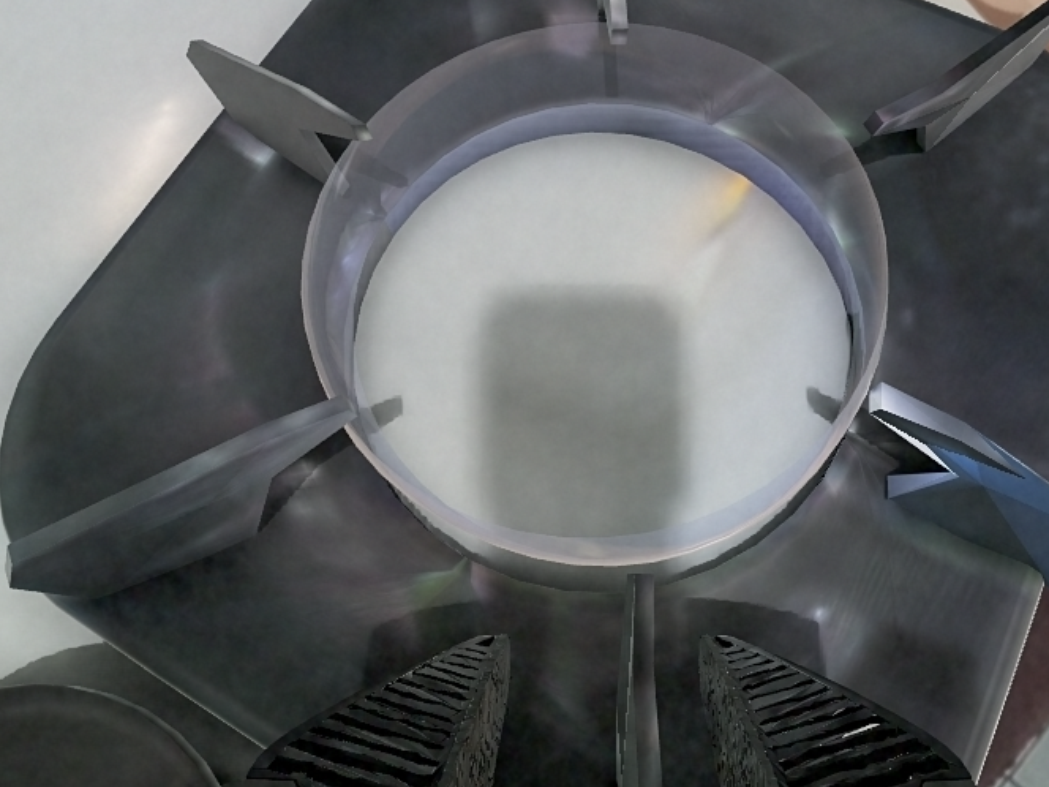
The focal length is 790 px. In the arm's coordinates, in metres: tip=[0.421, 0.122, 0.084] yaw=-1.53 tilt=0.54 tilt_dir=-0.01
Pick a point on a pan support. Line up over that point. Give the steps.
Pan support: pixel (218, 528)
Spot straight below the gripper: (600, 648)
Offset right in the picture ≈ -0.079 m
Offset up in the picture ≈ 0.023 m
Picture right, in the arm's axes = (cos(yaw), sin(yaw)) = (cos(-1.53), sin(-1.53)) = (0.041, -0.999)
Picture up, in the arm's axes = (-sin(yaw), cos(yaw)) = (0.999, 0.041)
Move = offset right × picture right + offset up × picture up = -0.079 × (0.041, -0.999) + 0.023 × (0.999, 0.041) = (0.020, 0.080) m
Target = tip + move = (0.421, 0.122) + (0.020, 0.080) = (0.441, 0.202) m
Length of the move = √(0.020² + 0.080²) = 0.082 m
Lined up before moving (within 0.02 m)? 0.082 ≥ 0.02, so no
